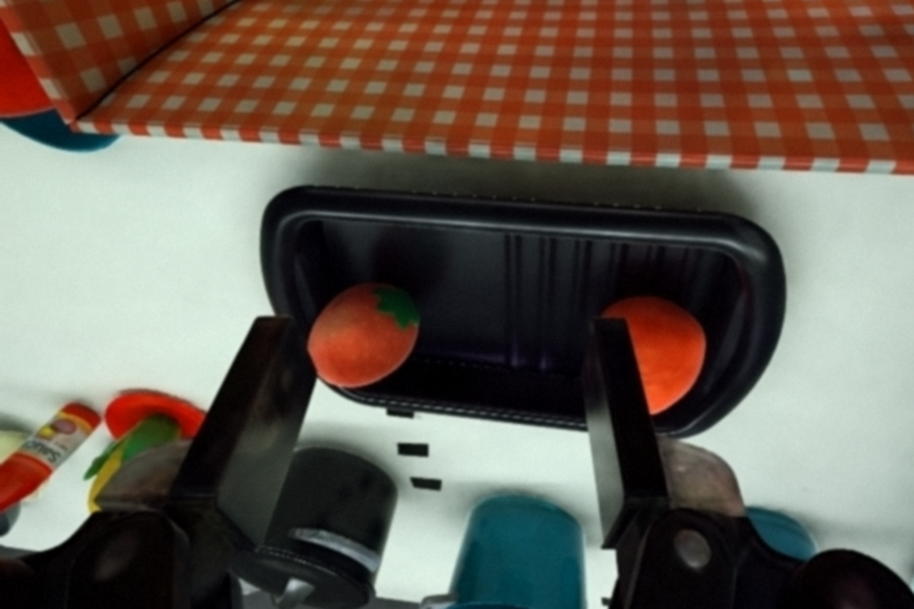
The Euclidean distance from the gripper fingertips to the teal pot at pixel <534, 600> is 32 cm.
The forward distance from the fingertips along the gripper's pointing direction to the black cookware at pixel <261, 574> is 4 cm.
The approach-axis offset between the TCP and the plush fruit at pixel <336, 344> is 7 cm.
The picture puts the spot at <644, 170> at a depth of 22 cm.
